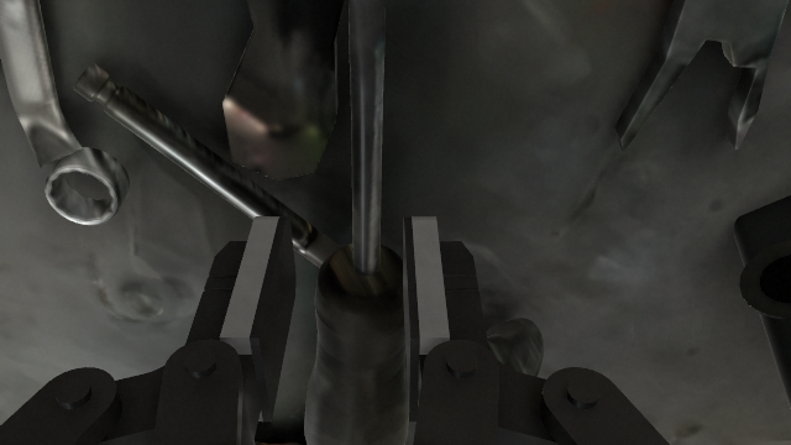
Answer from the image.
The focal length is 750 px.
[INFO] the steel rod @ (244, 199) lateral offset relative to the gripper: left: 1.1 inches
[INFO] the steel ring spanner @ (19, 15) distance (gripper tips): 3.7 inches
[INFO] sideways move to the red handled pliers @ (745, 42): right: 3.5 inches
[INFO] gap fingertips the spot at (317, 150): 1.6 inches
[INFO] the spot at (752, 267) side-to-side offset relative to the gripper: right: 4.0 inches
[INFO] the red handled pliers @ (745, 42) offset from the jaw tips along pointing direction: 1.6 inches
